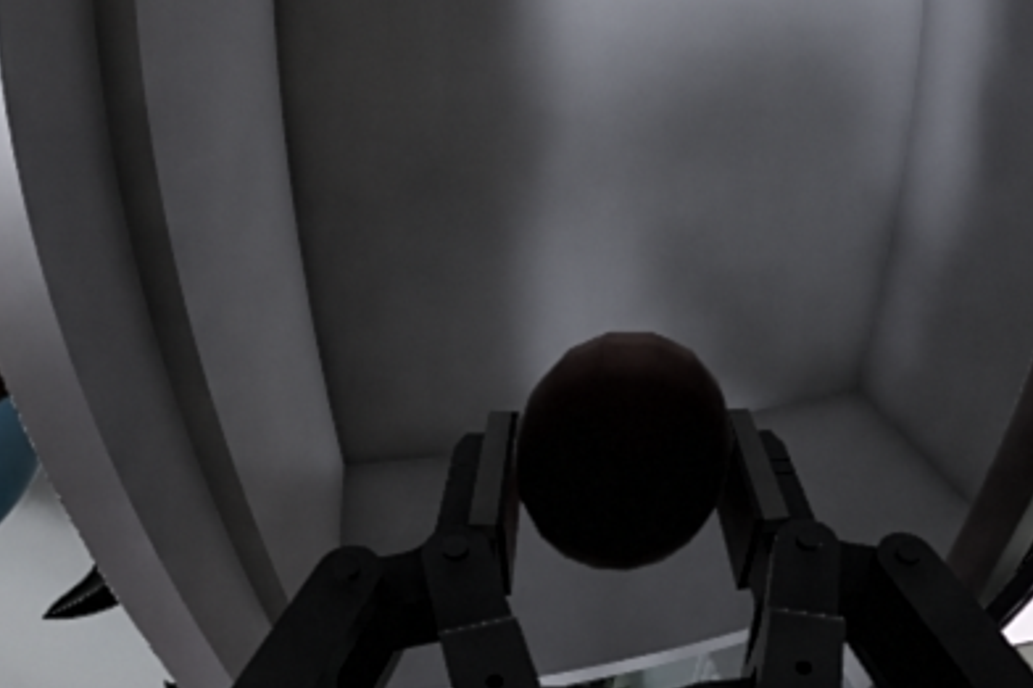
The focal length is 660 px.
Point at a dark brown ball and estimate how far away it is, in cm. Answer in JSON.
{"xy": [596, 457], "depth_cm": 11.8}
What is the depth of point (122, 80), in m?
0.097
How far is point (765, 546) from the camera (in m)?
0.112
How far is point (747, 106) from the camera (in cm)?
26.4
